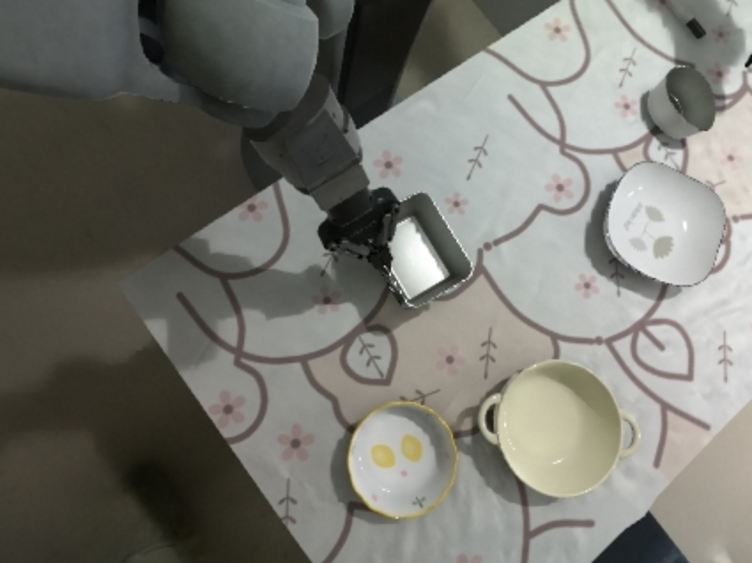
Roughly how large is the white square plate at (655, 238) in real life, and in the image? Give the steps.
Real size: about 18.2 cm
Edges: (610, 198), (718, 252)
Size in the image = sqrt((718 - 610)^2 + (252 - 198)^2) = 121 px
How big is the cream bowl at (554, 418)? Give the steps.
Real size: about 18.2 cm
Edges: (513, 375), (604, 481)
Size in the image = sqrt((604 - 513)^2 + (481 - 375)^2) = 140 px
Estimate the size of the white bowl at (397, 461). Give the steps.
Real size: about 14.4 cm
Edges: (347, 460), (456, 460)
Size in the image = 456 - 347 = 109 px
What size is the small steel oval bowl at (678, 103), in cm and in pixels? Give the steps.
Real size: about 10.9 cm
Edges: (661, 81), (708, 129)
Size in the image = sqrt((708 - 661)^2 + (129 - 81)^2) = 67 px
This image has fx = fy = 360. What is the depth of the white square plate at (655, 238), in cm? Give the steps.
Distance from the camera = focal length * real size / size in the image = 360 * 18.2 / 121 = 54.1 cm
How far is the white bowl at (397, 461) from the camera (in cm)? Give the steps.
Distance from the camera = focal length * real size / size in the image = 360 * 14.4 / 109 = 47.6 cm
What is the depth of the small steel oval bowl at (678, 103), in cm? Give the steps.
Distance from the camera = focal length * real size / size in the image = 360 * 10.9 / 67 = 58.6 cm
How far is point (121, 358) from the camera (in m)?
1.193
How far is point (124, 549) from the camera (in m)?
1.115
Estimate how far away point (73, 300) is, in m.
1.206
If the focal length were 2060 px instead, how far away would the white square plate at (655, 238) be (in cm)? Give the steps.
Distance from the camera = focal length * real size / size in the image = 2060 * 18.2 / 121 = 309.9 cm
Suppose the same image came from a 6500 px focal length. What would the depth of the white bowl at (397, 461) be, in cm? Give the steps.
Distance from the camera = focal length * real size / size in the image = 6500 * 14.4 / 109 = 858.7 cm
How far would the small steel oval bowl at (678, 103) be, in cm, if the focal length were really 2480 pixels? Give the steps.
Distance from the camera = focal length * real size / size in the image = 2480 * 10.9 / 67 = 403.5 cm
